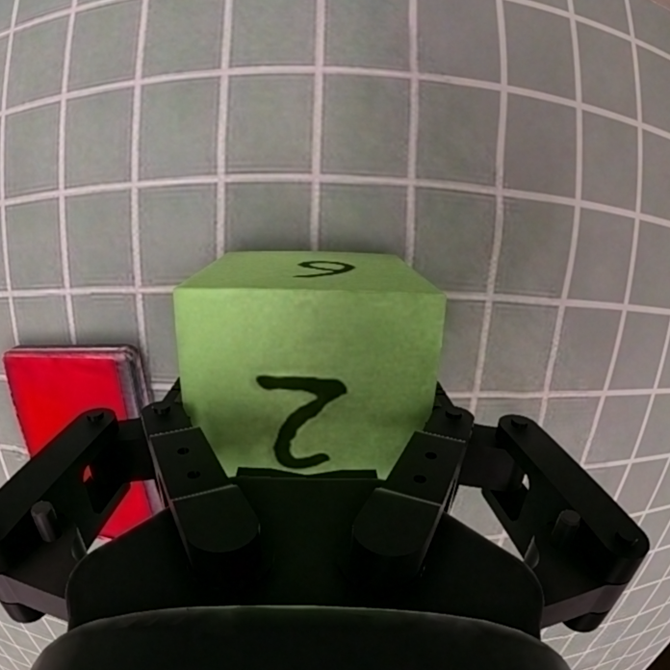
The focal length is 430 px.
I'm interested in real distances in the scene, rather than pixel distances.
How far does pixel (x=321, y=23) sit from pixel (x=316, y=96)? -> 35 mm
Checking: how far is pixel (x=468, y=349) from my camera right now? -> 191 mm
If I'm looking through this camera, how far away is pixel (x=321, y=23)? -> 147 mm
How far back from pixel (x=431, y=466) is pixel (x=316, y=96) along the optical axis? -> 75 mm
